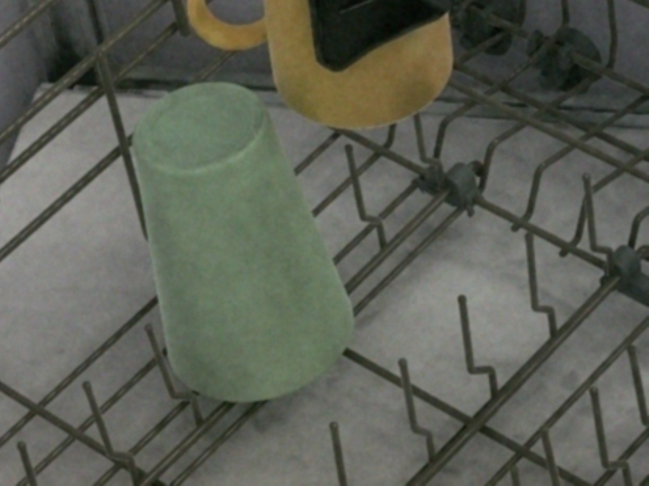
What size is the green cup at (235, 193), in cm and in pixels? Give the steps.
Physical size ≈ 14.7 cm
Edges: (216, 82), (271, 398)
Apparent size = √((271 - 216)² + (398 - 82)²) = 321 px
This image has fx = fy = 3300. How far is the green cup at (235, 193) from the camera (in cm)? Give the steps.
Depth = focal length · physical size / apparent size = 3300 · 14.7 / 321 = 151.1 cm
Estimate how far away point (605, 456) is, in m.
1.395
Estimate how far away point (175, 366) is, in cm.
151.0
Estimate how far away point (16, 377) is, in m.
1.585
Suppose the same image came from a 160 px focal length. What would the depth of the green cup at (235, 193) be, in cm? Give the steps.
Depth = focal length · physical size / apparent size = 160 · 14.7 / 321 = 7.3 cm
